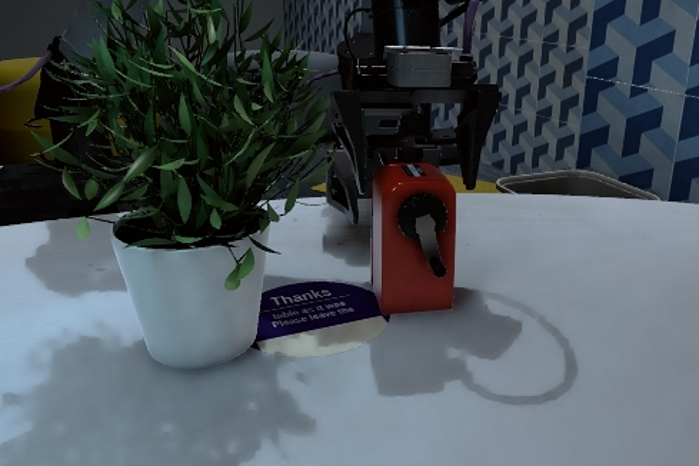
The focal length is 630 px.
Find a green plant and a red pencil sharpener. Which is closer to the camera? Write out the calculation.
Green plant: pixel (187, 212), depth ~ 37.0 cm
Red pencil sharpener: pixel (405, 233), depth ~ 49.9 cm
Compare the depths: 37.0 < 49.9
Closer to the camera: green plant
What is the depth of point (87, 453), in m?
0.362
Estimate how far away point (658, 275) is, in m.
0.629
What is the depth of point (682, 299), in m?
0.580
